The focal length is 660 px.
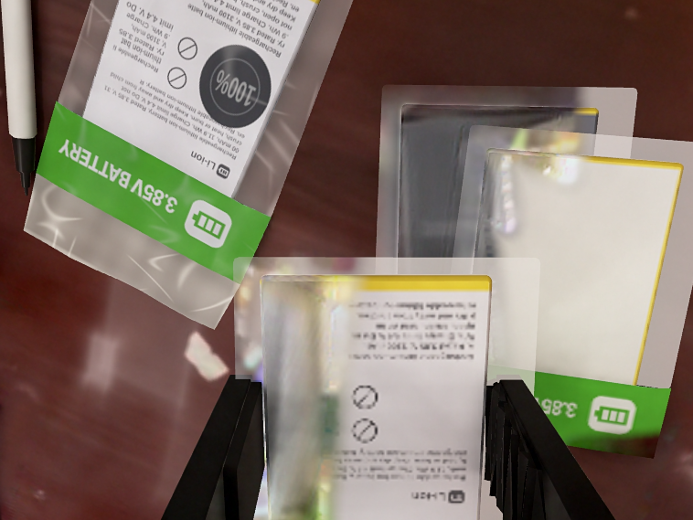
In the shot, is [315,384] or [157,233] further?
[157,233]

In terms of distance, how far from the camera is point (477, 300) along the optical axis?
0.175 m

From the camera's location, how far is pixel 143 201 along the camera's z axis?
256mm

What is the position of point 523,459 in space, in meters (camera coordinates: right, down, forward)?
(0.039, 0.044, 0.147)

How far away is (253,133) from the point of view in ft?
0.781

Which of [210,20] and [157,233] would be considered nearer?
[210,20]

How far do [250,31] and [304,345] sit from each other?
115 mm

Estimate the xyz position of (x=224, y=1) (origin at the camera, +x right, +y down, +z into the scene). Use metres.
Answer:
(-0.042, -0.088, 0.225)

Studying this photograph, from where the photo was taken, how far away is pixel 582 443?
9.61 inches

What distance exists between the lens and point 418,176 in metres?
0.230

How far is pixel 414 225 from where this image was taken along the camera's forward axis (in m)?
0.236

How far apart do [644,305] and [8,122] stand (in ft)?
0.796

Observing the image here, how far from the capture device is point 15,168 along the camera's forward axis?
260 millimetres

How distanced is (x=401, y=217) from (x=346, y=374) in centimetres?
7.5

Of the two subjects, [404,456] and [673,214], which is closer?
[404,456]

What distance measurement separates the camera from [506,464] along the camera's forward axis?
0.534 ft

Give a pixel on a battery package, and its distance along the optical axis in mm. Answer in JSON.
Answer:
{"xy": [173, 77], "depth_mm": 238}

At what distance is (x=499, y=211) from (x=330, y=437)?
0.095 metres
